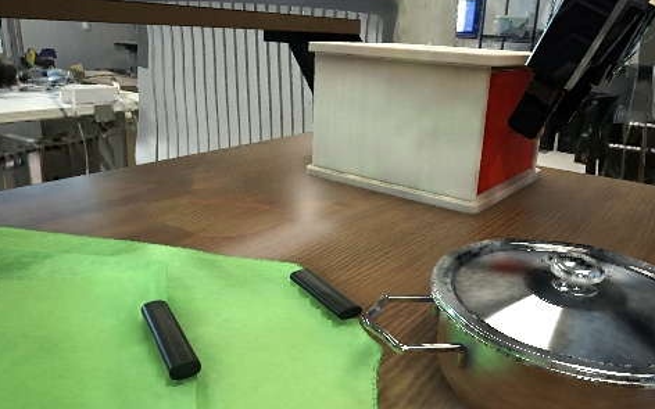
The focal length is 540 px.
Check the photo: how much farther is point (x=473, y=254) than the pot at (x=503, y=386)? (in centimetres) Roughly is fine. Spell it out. Six centimetres.
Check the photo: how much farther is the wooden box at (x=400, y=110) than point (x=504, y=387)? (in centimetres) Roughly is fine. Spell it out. Twenty-three centimetres.
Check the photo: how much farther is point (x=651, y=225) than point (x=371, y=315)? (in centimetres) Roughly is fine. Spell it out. Seventeen centimetres.
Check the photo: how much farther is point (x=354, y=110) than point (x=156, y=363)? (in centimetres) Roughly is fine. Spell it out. Twenty-two centimetres.
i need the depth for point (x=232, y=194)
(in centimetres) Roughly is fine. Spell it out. Thirty-nine centimetres.
